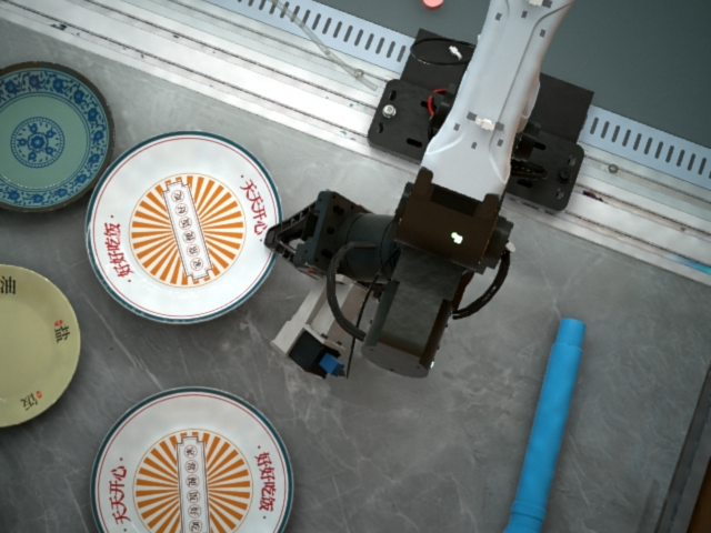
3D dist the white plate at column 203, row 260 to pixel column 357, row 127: 0.7 feet.
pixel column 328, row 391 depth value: 4.3 feet.
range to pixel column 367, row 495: 4.3 feet.
